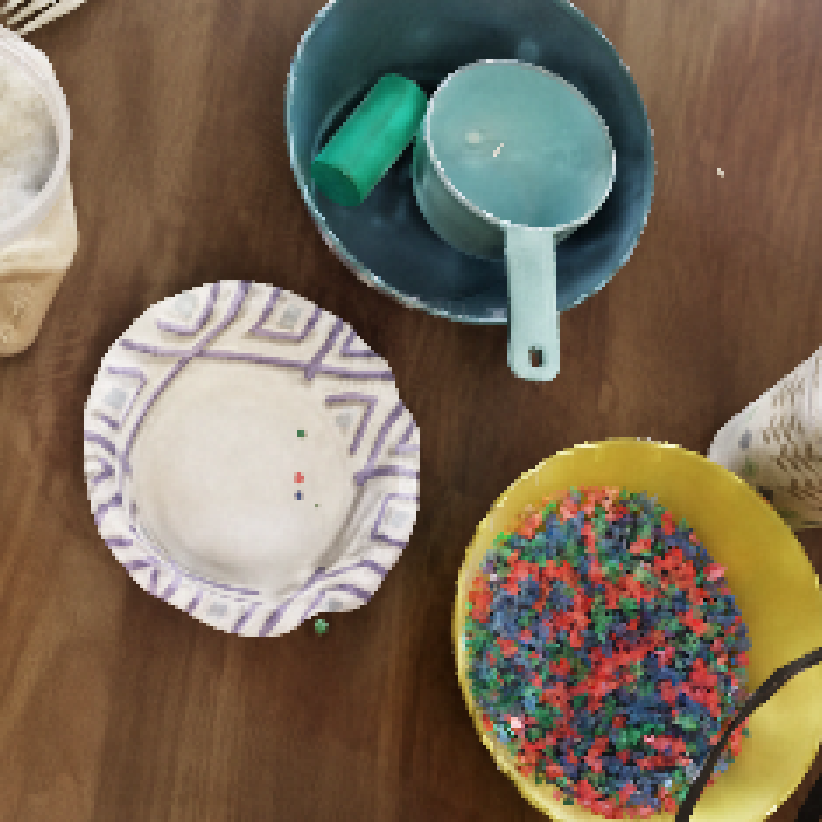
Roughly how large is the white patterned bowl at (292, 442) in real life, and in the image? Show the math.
Physical size ≈ 15.1 cm
Edge pixels: (98, 375), (405, 543)
Apparent size = sqrt((405 - 98)^2 + (543 - 375)^2) = 350 px
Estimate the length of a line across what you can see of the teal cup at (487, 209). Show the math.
Physical size ≈ 7.4 cm
Edge pixels: (413, 188), (570, 234)
Apparent size = sqrt((570 - 413)^2 + (234 - 188)^2) = 164 px
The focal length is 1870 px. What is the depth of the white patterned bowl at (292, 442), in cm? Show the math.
Distance = focal length * physical size / apparent size = 1870 * 15.1 / 350 = 80.7 cm
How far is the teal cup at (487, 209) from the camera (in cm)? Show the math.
Distance = focal length * physical size / apparent size = 1870 * 7.4 / 164 = 84.4 cm
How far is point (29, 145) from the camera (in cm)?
71.2
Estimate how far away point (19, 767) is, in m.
0.777
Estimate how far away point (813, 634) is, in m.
0.820
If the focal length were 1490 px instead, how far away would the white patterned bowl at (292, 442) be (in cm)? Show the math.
Distance = focal length * physical size / apparent size = 1490 * 15.1 / 350 = 64.3 cm
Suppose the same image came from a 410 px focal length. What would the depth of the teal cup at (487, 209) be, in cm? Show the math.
Distance = focal length * physical size / apparent size = 410 * 7.4 / 164 = 18.5 cm
